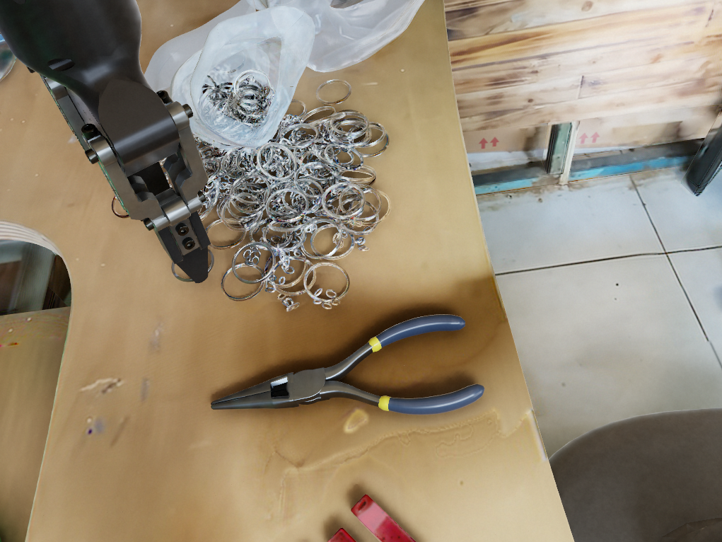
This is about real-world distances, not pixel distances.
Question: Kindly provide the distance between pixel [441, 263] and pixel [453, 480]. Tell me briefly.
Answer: From pixel [441, 263] to pixel [453, 480] it is 0.115 m.

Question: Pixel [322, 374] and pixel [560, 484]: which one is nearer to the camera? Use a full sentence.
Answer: Comparing pixel [322, 374] and pixel [560, 484], the smaller distance from the camera belongs to pixel [322, 374].

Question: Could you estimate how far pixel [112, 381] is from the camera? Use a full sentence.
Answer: In this image, the depth of pixel [112, 381] is roughly 0.319 m.

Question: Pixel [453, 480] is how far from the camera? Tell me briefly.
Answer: The camera sees pixel [453, 480] at a depth of 0.269 m.

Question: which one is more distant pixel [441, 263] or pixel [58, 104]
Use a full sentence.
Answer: Of pixel [441, 263] and pixel [58, 104], the one with the larger depth is pixel [441, 263].

